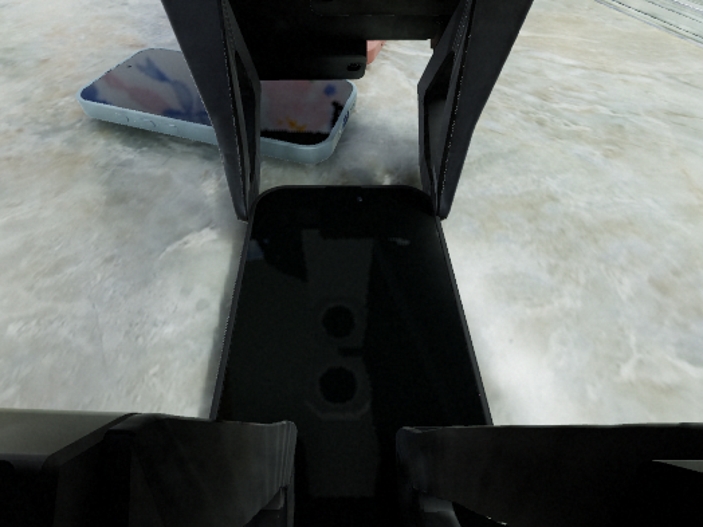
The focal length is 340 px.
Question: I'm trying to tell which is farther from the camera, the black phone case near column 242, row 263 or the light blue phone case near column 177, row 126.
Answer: the light blue phone case

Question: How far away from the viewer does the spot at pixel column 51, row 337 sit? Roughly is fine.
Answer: 11 centimetres

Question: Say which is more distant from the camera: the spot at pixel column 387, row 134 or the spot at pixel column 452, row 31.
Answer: the spot at pixel column 387, row 134

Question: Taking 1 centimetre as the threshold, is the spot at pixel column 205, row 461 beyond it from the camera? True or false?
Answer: true

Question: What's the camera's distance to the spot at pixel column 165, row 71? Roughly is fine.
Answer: 19 centimetres

